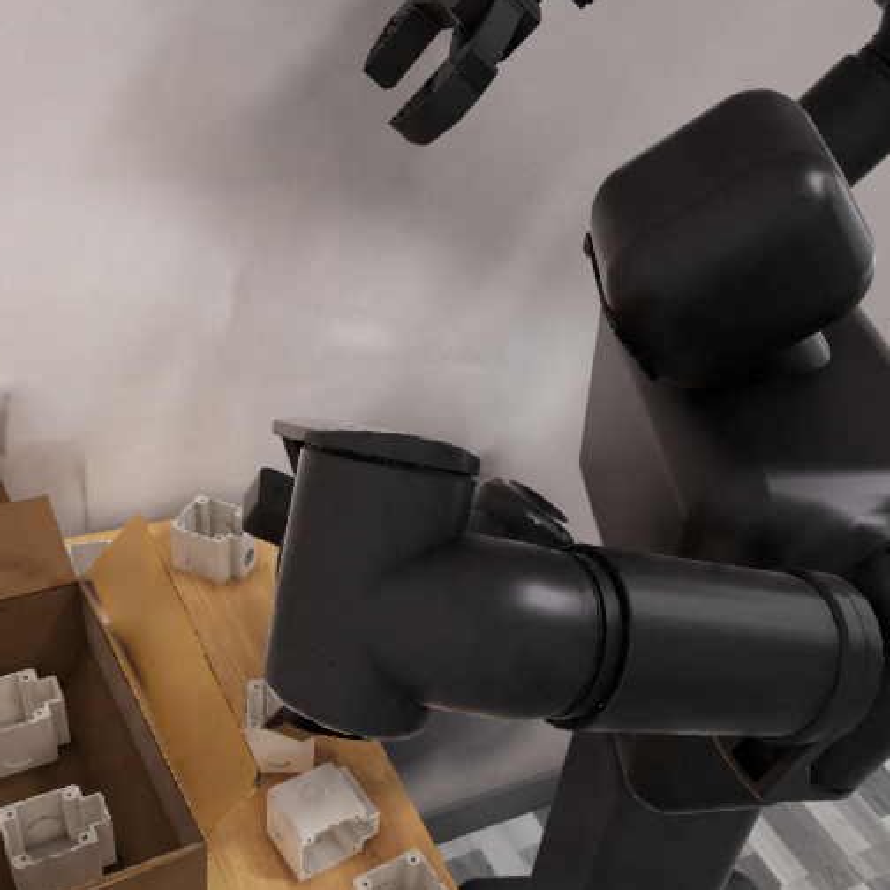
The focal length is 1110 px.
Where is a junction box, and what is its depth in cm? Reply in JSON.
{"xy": [20, 705], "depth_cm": 90.2}
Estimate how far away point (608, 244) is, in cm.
66.5
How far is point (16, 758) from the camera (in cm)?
86.4
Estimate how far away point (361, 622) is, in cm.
44.5
